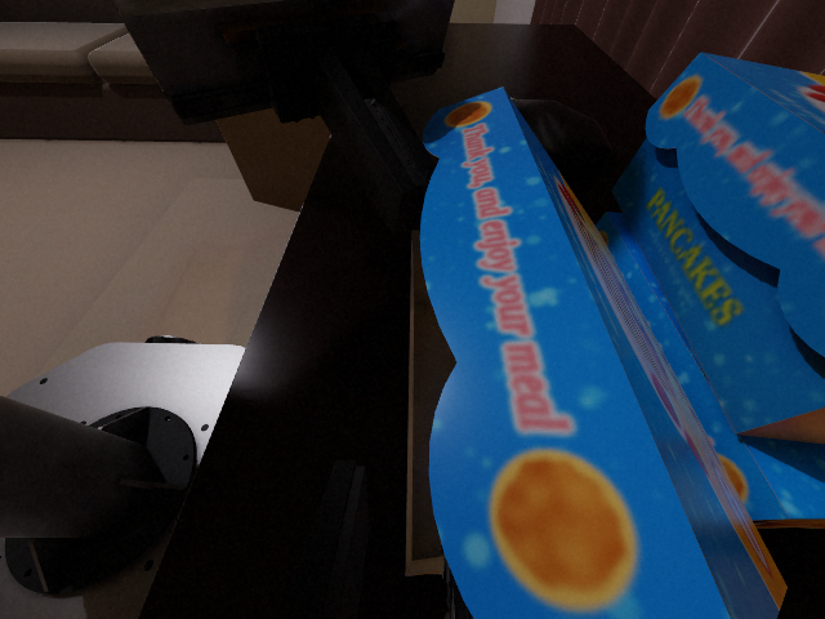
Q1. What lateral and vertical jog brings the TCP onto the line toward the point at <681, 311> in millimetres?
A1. Right by 128 mm and up by 45 mm

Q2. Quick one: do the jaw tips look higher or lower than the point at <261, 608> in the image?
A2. Higher

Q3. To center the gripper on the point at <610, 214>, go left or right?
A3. Right

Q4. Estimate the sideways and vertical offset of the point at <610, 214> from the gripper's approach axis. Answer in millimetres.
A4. Right by 129 mm and up by 88 mm

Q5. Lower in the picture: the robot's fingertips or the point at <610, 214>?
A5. The robot's fingertips

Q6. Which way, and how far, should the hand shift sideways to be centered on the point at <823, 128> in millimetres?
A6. Right by 139 mm

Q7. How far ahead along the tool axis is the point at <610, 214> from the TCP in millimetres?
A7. 128 mm

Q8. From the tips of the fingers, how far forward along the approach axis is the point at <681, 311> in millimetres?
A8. 60 mm

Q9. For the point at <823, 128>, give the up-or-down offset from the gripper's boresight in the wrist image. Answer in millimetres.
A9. Up by 115 mm

